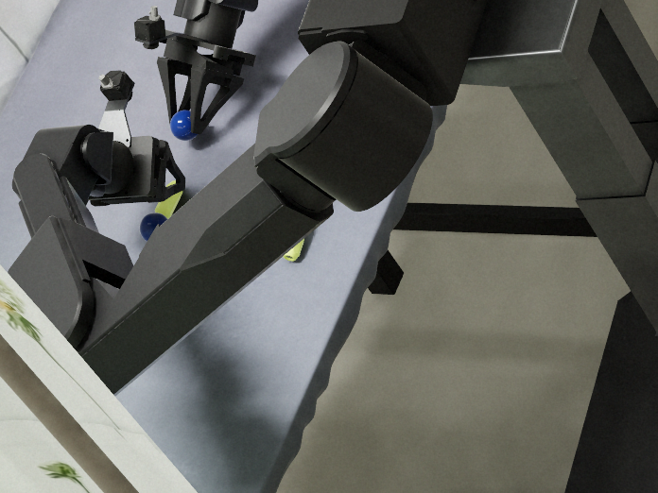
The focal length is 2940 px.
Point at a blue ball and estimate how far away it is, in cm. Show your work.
Location: (181, 122)
Edge pixels: (177, 112), (186, 140)
Apparent size = sqrt((186 - 177)**2 + (140 - 112)**2) = 29 px
True size ~ 3.3 cm
Depth = focal length * true size / apparent size = 2940 * 3.3 / 29 = 334.6 cm
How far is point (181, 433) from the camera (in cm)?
304.0
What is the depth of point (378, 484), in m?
3.888
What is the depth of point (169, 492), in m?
2.553
